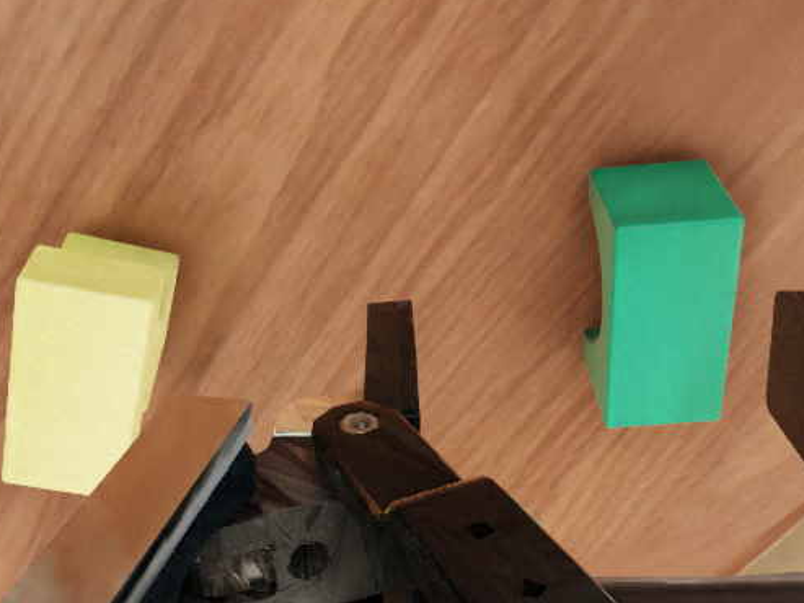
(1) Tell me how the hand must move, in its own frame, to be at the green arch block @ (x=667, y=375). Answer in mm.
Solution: You'd move 35 millimeters to the right, 42 millimeters down and 68 millimeters forward.
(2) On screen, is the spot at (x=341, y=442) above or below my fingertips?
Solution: In the camera image, the spot at (x=341, y=442) is below the fingertips.
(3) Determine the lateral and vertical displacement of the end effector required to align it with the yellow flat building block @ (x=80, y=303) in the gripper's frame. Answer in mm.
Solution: The sideways and vertical offset from the gripper's axis to the yellow flat building block @ (x=80, y=303) is 98 millimeters to the left and 12 millimeters down.
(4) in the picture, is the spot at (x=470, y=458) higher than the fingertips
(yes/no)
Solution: No.
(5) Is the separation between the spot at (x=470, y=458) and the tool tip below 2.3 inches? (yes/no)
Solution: no
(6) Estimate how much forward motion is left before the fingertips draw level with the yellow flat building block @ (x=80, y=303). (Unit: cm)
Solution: The yellow flat building block @ (x=80, y=303): 4.1 centimeters.
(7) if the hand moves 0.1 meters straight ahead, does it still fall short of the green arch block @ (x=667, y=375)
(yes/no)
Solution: no
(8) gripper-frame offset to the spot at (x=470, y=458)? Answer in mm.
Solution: Measured from the fingertips in the gripper's frame, the spot at (x=470, y=458) lies 8 millimeters to the left, 90 millimeters down and 107 millimeters forward.
